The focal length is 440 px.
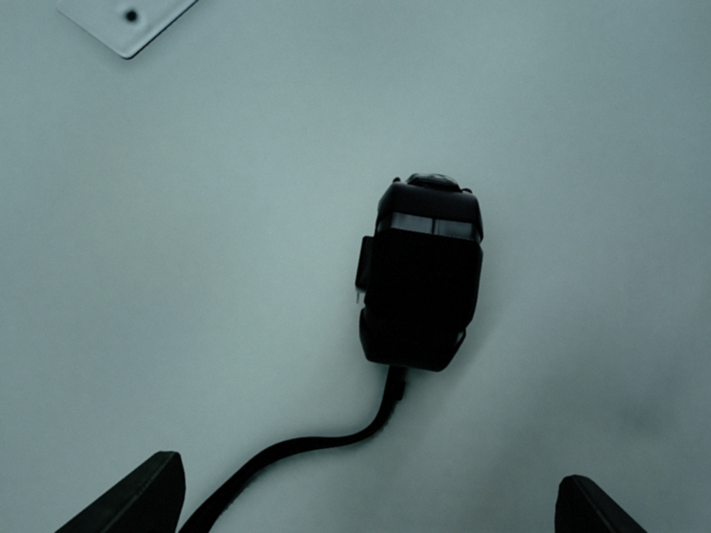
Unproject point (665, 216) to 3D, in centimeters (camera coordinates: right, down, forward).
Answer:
(18.4, -3.0, 25.8)

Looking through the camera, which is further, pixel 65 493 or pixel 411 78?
pixel 411 78

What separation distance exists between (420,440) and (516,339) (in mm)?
75

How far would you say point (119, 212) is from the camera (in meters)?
0.26

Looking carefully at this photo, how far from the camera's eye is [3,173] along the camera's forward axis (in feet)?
0.86

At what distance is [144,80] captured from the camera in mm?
282

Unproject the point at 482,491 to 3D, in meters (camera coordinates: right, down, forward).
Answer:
(0.062, 0.111, 0.214)

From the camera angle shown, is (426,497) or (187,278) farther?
(187,278)

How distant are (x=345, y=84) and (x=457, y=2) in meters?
0.10

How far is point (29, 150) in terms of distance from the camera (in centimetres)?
26.7

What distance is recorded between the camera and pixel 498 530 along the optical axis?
20.9 centimetres

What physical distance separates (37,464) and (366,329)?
0.18 m

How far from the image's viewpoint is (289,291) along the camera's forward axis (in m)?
0.24

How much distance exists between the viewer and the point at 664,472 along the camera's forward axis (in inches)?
8.56

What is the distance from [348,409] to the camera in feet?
0.74

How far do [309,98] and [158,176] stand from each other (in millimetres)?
106

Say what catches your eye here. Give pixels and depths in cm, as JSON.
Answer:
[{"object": "black boxy gadget", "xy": [418, 305], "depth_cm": 16.2}]
